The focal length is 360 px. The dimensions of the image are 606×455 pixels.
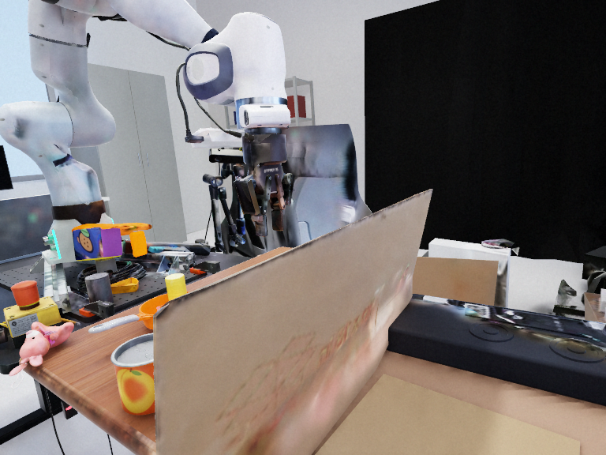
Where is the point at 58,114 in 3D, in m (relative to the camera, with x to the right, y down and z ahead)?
(-0.573, -0.266, 0.850)

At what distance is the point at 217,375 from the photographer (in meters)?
0.29

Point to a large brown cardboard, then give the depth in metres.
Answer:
[282,390], 0.387 metres

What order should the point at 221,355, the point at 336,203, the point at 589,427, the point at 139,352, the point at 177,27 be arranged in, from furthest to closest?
the point at 336,203 → the point at 177,27 → the point at 589,427 → the point at 139,352 → the point at 221,355

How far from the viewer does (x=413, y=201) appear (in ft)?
2.00

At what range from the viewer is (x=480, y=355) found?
57.4 cm

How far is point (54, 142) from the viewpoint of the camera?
0.84m

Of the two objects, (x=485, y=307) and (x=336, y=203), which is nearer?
(x=485, y=307)

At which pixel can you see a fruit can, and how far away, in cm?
(143,347), 40.1 cm

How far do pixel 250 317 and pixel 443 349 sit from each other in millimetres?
430

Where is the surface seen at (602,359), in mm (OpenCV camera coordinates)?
(427, 187, 517)

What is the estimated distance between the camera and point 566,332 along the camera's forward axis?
1.942ft

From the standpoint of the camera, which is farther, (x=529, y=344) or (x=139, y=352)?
(x=529, y=344)

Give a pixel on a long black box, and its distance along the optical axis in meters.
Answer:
[503, 337], 0.591 meters

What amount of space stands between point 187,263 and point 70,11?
608 millimetres

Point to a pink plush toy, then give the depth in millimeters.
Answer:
(36, 340), 484 millimeters

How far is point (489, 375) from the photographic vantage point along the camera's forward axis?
572 mm

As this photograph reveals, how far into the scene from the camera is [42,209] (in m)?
1.27

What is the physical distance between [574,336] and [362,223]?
42.8cm

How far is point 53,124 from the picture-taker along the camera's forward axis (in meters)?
0.84

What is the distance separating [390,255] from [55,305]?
23.55 inches
